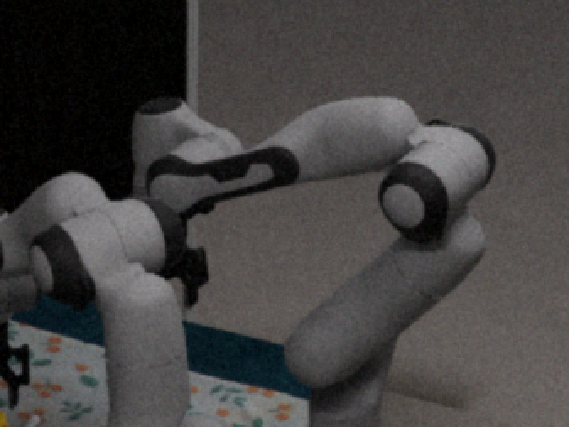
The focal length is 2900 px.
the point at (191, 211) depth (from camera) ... 4.3 meters.
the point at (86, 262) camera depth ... 3.9 meters.
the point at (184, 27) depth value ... 5.9 meters.
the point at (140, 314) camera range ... 3.8 meters.
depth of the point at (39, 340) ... 5.0 meters.
